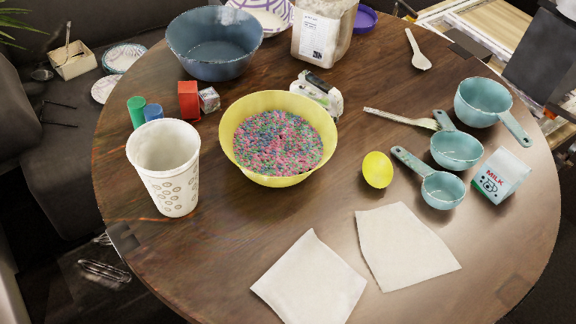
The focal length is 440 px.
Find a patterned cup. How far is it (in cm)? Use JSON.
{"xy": [166, 158], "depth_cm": 61.6}
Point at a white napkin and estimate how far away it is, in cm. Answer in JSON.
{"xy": [309, 283], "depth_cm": 56.9}
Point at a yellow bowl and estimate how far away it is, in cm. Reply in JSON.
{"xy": [232, 121], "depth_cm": 67.7}
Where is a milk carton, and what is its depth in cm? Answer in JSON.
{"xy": [499, 185], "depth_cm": 64.8}
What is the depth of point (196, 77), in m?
0.80
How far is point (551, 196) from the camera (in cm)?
68.8
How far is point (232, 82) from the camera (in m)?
0.81
